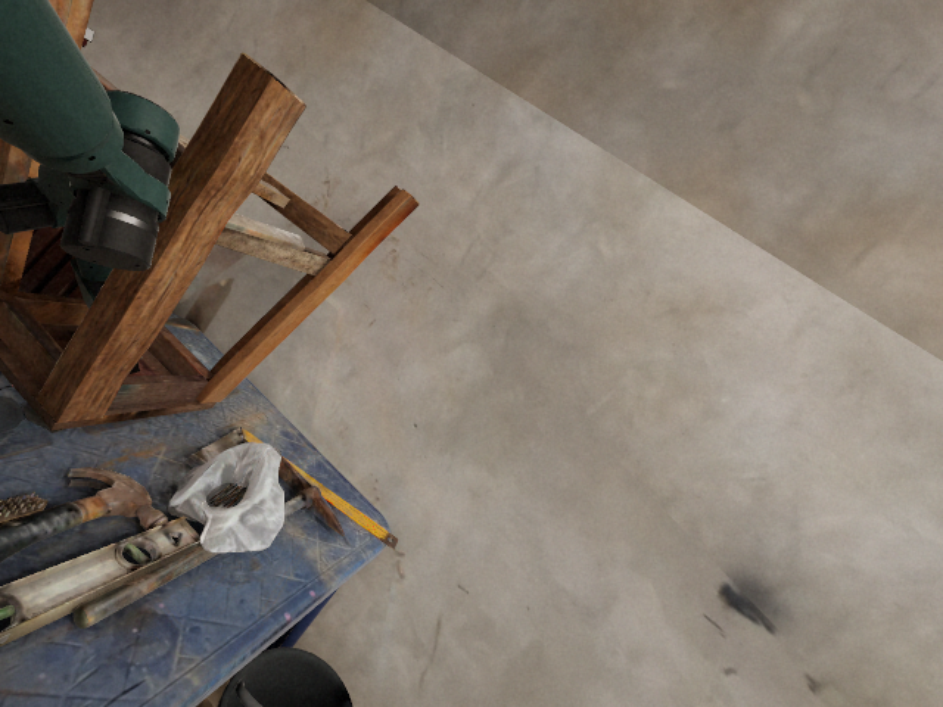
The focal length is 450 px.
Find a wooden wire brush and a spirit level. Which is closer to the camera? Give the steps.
Wooden wire brush: pixel (6, 510), depth ≈ 49.5 cm
Spirit level: pixel (33, 597), depth ≈ 44.6 cm
Compare the depths: 44.6 < 49.5
Closer to the camera: spirit level
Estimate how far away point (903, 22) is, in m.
0.715
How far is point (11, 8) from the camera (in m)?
0.196
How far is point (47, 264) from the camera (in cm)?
113.6
